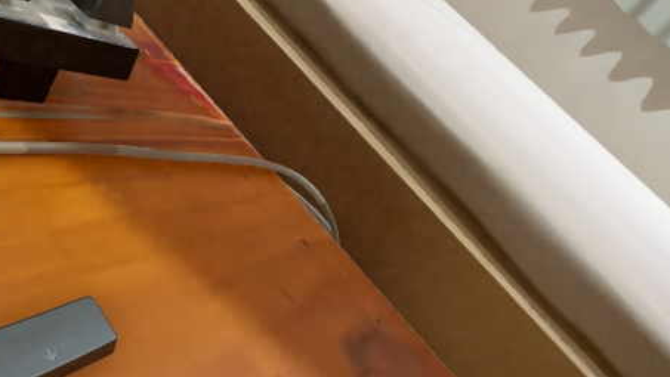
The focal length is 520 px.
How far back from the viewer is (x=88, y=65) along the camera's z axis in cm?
19.8

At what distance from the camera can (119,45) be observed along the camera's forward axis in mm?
203

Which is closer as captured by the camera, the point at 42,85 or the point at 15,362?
the point at 15,362

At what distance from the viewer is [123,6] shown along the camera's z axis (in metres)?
0.20

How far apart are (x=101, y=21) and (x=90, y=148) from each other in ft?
0.16

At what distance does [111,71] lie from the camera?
20.6 centimetres

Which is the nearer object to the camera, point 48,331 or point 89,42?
point 48,331

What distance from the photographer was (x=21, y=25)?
17.2 cm

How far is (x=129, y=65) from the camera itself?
211 mm

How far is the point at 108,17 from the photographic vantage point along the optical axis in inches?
7.78

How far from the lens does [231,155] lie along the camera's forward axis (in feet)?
0.86

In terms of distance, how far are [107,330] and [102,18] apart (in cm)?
11.9

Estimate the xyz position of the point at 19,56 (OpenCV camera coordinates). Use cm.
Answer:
(-10.8, -4.4, 17.8)

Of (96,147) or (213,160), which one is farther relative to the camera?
(213,160)

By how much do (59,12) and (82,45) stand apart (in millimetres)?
17

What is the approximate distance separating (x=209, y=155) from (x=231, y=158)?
0.048 ft

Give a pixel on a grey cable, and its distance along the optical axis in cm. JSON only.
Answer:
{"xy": [28, 147], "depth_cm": 17.9}

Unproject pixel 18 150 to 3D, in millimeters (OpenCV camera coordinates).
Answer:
(-109, -13, 176)
